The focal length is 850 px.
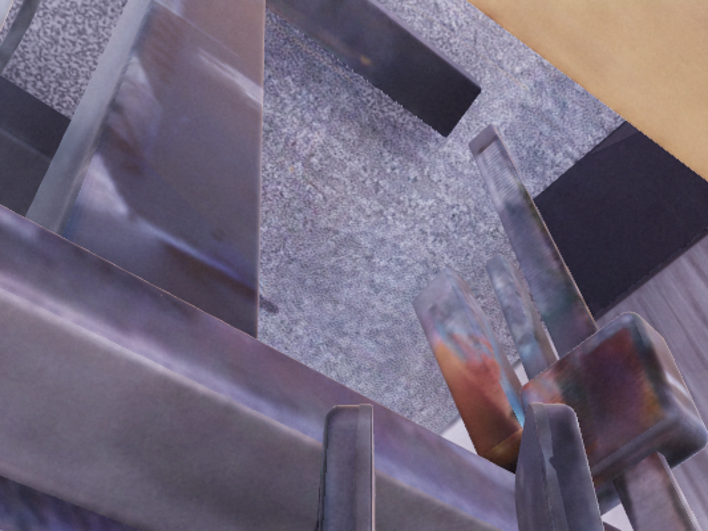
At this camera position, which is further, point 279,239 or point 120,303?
point 279,239

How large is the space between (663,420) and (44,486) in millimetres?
168

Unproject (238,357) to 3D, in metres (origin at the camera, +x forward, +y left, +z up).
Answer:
(0.185, 0.025, -0.020)

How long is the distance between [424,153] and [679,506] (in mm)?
850

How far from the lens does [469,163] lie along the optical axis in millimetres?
1071

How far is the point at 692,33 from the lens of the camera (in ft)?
1.036

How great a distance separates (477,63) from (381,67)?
5.62 inches

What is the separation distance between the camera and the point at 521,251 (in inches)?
14.17

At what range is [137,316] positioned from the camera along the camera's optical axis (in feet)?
0.567

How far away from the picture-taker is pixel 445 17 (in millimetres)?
967

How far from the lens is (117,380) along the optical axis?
0.549 ft

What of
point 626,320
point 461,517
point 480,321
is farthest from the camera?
point 480,321

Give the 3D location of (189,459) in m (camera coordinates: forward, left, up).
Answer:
(0.181, 0.035, -0.041)

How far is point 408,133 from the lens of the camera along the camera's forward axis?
104.2 cm

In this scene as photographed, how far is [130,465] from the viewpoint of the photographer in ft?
0.591

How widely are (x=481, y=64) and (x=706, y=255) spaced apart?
348 mm

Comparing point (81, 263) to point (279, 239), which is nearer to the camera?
point (81, 263)

